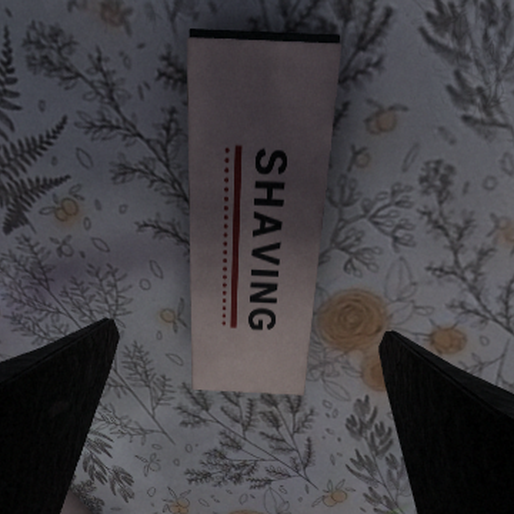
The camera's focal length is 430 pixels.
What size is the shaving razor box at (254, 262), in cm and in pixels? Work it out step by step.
Real span ≈ 16.1 cm
Endpoints: (249, 392), (264, 31)
Span in the image = √((264 − 249)² + (392 − 31)²) = 361 px
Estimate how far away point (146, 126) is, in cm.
20.3
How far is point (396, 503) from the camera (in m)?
0.292
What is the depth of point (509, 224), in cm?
21.6
